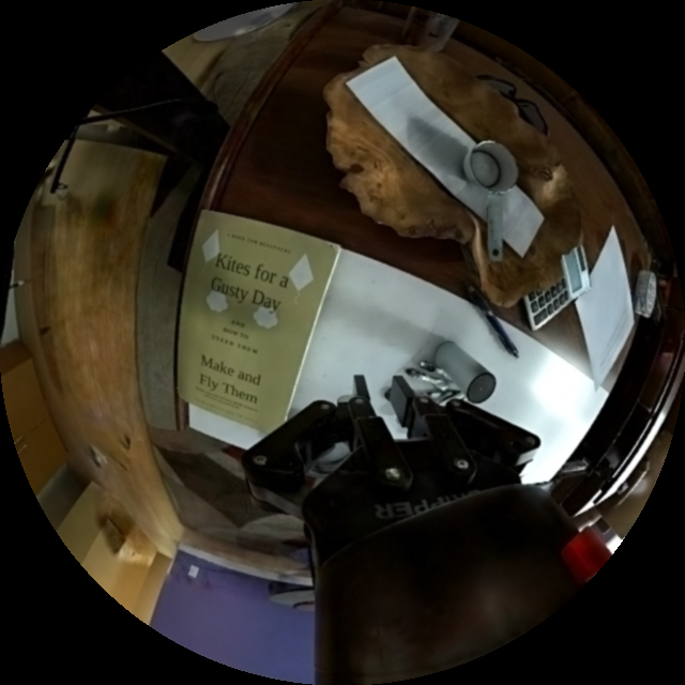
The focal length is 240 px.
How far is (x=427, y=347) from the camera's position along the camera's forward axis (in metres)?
0.254

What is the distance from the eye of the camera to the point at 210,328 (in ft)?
0.667

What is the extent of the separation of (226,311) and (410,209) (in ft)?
0.605

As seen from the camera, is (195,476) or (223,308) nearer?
(223,308)

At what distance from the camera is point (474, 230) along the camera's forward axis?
165mm

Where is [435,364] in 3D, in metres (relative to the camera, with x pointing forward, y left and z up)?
(0.261, -0.108, -0.026)

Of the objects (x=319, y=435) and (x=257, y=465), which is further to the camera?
(x=319, y=435)

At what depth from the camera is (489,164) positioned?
160mm

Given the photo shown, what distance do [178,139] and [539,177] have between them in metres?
0.503

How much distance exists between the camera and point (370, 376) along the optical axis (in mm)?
264

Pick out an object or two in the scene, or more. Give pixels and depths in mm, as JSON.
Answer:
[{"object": "cylindrical container", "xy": [462, 369], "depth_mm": 196}, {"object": "book", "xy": [245, 311], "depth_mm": 201}, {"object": "blue pen", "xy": [501, 333], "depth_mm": 239}, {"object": "white printed paper sheet", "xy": [599, 323], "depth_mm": 246}, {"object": "brown irregular bowl", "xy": [367, 156], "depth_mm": 148}, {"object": "white paper strip", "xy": [445, 146], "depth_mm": 166}]

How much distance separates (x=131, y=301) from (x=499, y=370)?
3.503 feet

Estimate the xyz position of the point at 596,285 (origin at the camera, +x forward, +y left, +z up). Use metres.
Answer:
(0.223, -0.428, 0.096)

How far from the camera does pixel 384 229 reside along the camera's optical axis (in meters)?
0.211

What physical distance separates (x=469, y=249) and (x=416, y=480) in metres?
0.185

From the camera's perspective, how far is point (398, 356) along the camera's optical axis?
0.842 feet

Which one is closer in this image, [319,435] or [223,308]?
[319,435]

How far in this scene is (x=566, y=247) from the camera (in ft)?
0.543
